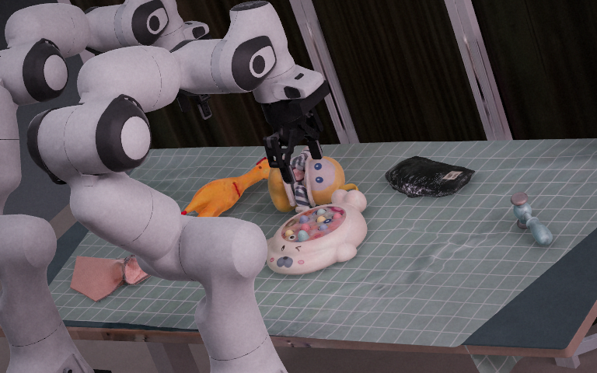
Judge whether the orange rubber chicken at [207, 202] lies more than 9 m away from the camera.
No
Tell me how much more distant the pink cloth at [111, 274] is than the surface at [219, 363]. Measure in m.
Around 0.73 m
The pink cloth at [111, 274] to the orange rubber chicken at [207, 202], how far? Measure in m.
Around 0.28 m
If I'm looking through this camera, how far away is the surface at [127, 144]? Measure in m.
Around 2.75 m
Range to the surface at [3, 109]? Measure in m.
Around 3.31 m
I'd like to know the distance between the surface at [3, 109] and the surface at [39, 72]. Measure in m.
Around 0.10 m
